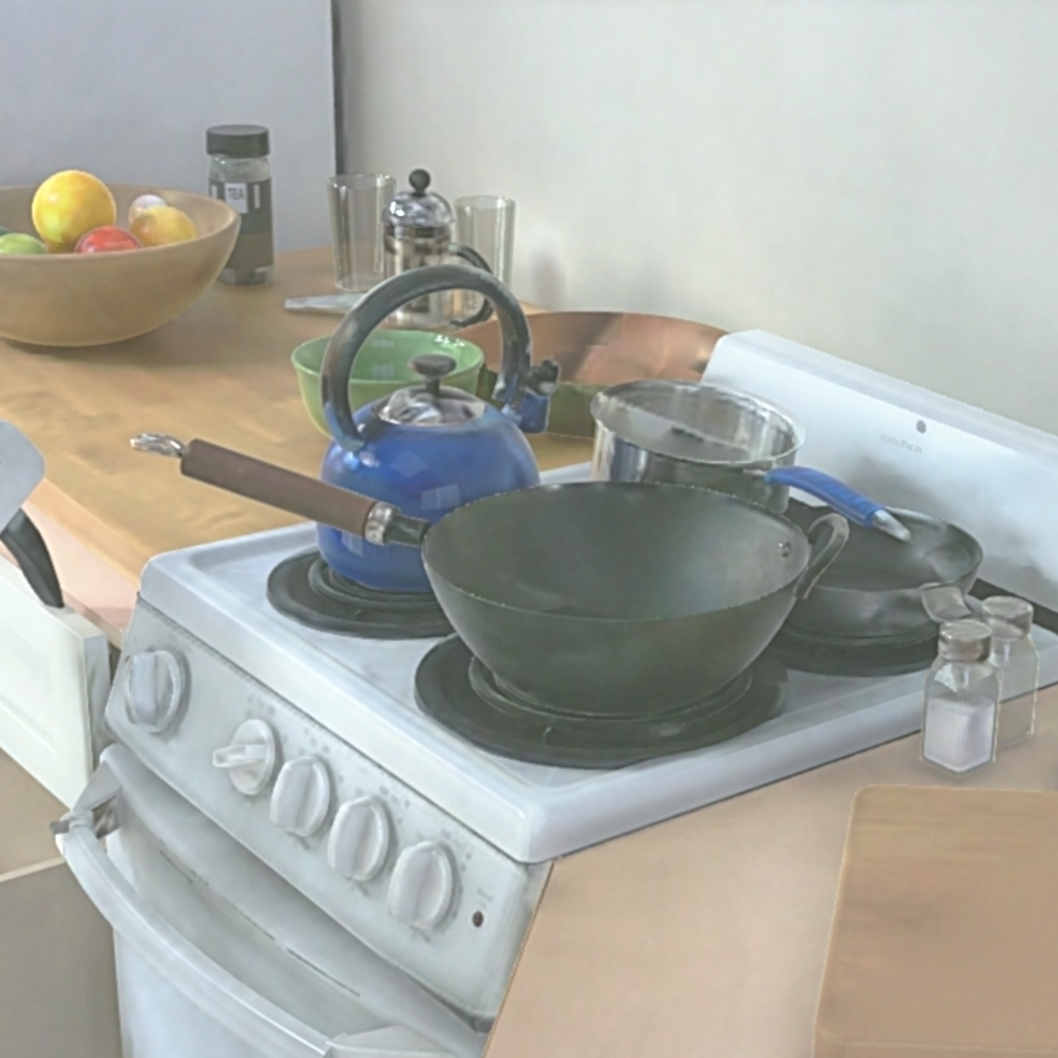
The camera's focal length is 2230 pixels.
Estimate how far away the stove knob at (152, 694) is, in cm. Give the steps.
Physical size ≈ 5.4 cm
Opposite edges: (152, 652), (152, 730)
Size in pixels = 730 - 652 = 78 px
Distance from the camera = focal length * physical size / size in pixels = 2230 * 5.4 / 78 = 154.4 cm
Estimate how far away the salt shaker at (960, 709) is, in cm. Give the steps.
Physical size ≈ 9.8 cm
Opposite edges: (955, 777), (967, 620)
Size in pixels = sqrt((967 - 955)^2 + (777 - 620)^2) = 157 px
Distance from the camera = focal length * physical size / size in pixels = 2230 * 9.8 / 157 = 139.2 cm
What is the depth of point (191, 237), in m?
2.220
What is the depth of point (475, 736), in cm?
133.8
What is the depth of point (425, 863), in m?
1.297
